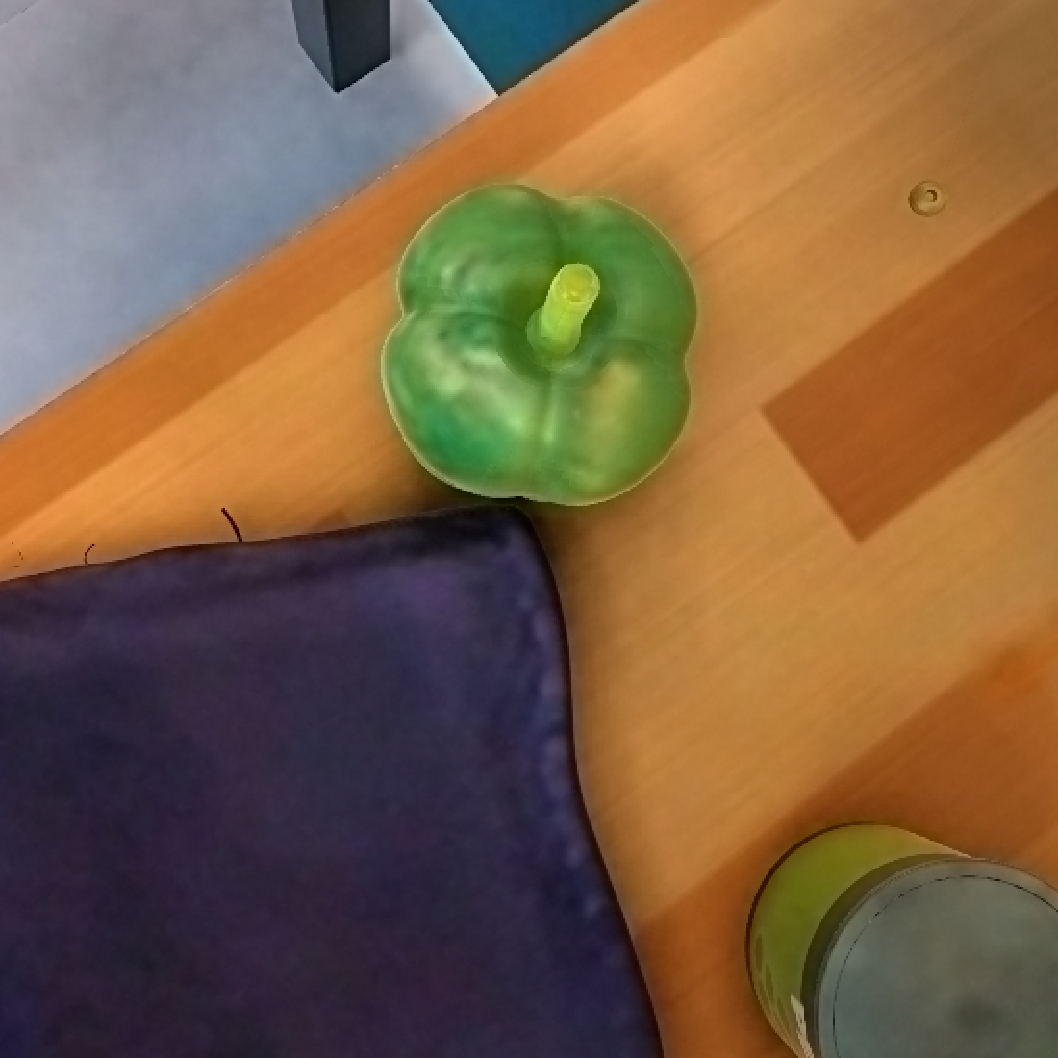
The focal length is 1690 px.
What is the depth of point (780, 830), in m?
0.290
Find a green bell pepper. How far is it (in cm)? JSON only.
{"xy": [504, 277], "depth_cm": 24.3}
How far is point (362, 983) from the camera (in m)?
0.275
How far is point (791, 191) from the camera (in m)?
0.308
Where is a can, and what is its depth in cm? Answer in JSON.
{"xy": [843, 932], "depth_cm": 23.5}
